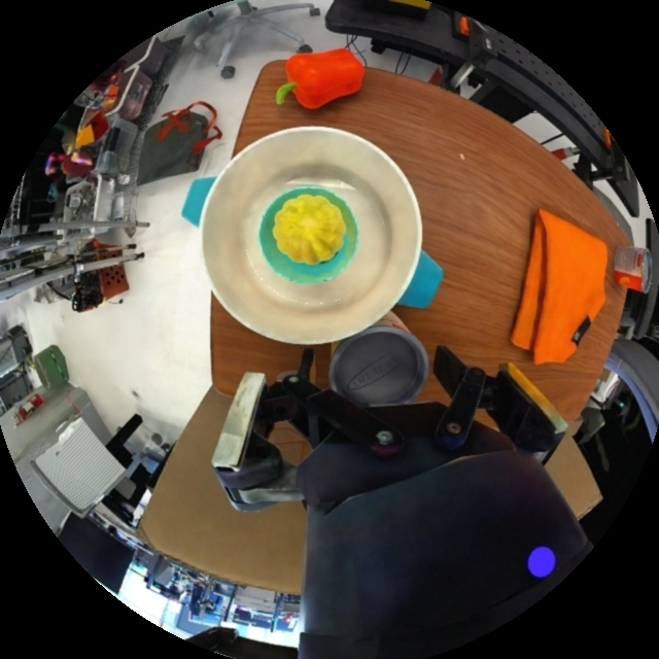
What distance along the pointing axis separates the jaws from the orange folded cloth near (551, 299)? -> ~0.6 cm
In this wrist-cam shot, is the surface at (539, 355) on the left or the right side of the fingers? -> Right
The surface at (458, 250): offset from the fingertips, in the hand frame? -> Right: 7.4 cm / up: 7.9 cm / forward: 2.7 cm
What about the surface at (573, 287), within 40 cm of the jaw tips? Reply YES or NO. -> YES
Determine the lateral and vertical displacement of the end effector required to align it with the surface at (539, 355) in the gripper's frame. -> Right: 18.6 cm / down: 1.2 cm
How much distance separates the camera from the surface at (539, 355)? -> ~17.8 cm
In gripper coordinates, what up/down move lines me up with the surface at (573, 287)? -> Up: 6.4 cm
